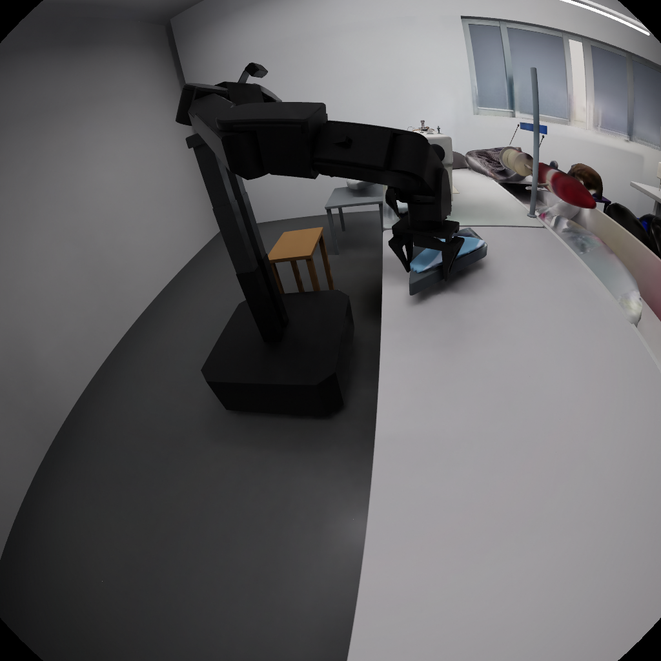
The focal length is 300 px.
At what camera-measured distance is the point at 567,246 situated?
1.945 feet

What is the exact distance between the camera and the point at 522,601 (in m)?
0.159

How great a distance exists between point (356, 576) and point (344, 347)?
895 mm

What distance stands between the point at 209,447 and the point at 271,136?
4.134 feet

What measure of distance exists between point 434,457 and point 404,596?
0.159 m

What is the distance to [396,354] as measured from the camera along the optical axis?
440mm

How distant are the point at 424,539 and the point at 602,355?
15.46 inches

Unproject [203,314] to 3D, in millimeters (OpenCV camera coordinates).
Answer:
(-935, -121, 2079)

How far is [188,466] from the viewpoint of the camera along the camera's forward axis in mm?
1147

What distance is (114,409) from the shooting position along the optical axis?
1481 millimetres

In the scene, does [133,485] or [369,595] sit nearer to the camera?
[369,595]

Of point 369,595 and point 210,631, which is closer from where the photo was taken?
point 369,595

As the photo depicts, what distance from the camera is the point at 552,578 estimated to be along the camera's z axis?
164 mm

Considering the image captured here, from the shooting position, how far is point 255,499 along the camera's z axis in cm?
100.4

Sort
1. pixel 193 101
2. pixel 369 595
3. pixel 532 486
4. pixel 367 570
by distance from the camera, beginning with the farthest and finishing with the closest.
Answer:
1. pixel 193 101
2. pixel 532 486
3. pixel 367 570
4. pixel 369 595

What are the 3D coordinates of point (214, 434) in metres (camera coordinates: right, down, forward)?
(-0.535, 0.478, 1.268)

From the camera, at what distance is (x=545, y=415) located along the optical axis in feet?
1.005
